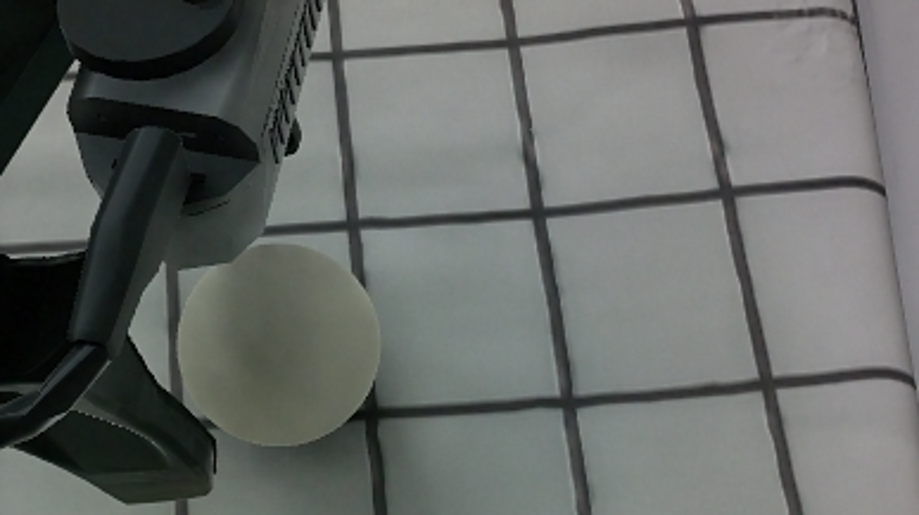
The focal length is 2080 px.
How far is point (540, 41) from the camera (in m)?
0.471
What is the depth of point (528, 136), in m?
0.459
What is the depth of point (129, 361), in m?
0.344
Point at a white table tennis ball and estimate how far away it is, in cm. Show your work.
Position in the image: (279, 331)
Endpoints: (279, 242), (279, 445)
Span in pixels = 445 − 242 = 203 px
Actual span ≈ 4.0 cm
Distance = focal length × actual span / span in pixels = 2080 × 4.0 / 203 = 41.0 cm
